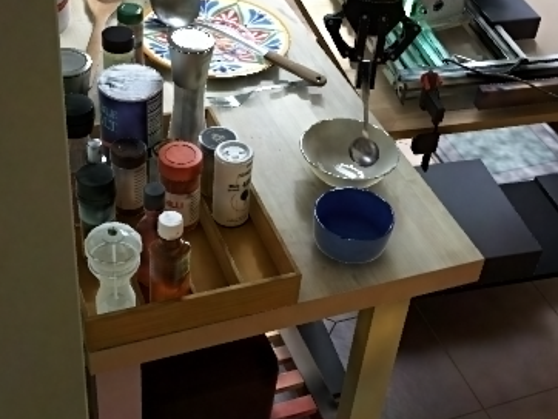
Let me know the depth of the surface at column 489, row 375.
Answer:
2.26 metres.
What's the depth to the clear container at column 113, row 250?
Answer:
0.98 metres.
From the camera, how far is the metal utensil at column 370, row 151?
Answer:
1.20 metres.
So how far away from us is the white shaker canister at column 224, row 197 in this picture?
Answer:
1.17 metres.
